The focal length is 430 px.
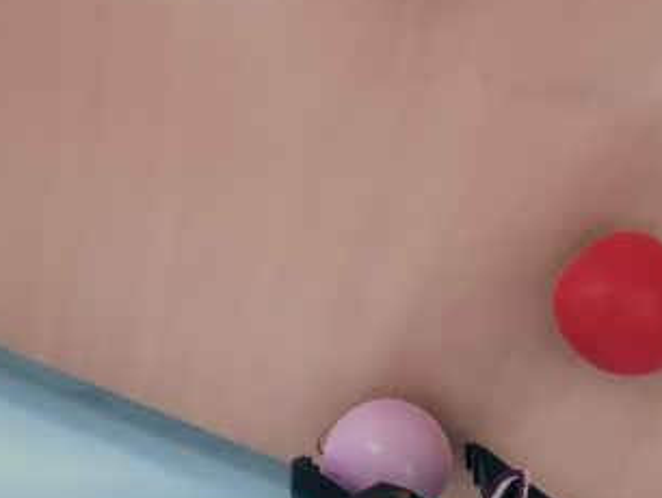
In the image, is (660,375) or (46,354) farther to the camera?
(46,354)

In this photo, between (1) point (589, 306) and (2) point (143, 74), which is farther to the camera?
(2) point (143, 74)

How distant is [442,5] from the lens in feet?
0.542

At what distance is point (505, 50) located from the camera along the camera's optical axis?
0.526ft

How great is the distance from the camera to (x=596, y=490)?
17.8 cm

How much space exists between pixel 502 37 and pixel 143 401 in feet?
0.814

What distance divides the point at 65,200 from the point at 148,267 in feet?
0.164

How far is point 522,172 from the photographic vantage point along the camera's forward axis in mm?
165

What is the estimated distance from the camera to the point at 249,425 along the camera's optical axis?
0.232 meters

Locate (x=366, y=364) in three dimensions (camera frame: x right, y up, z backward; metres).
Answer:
(0.019, -0.056, -0.204)

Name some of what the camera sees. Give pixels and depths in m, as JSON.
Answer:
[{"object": "red tomato", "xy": [606, 312], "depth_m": 0.121}]

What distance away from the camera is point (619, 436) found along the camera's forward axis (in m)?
0.170

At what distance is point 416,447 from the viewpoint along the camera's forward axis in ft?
0.508

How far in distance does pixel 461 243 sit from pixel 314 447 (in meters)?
0.131

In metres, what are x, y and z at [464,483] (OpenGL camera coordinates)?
(0.067, -0.118, -0.199)

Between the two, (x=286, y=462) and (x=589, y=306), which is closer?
(x=589, y=306)

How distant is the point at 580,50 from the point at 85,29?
8.08 inches

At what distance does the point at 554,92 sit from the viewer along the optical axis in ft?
0.514
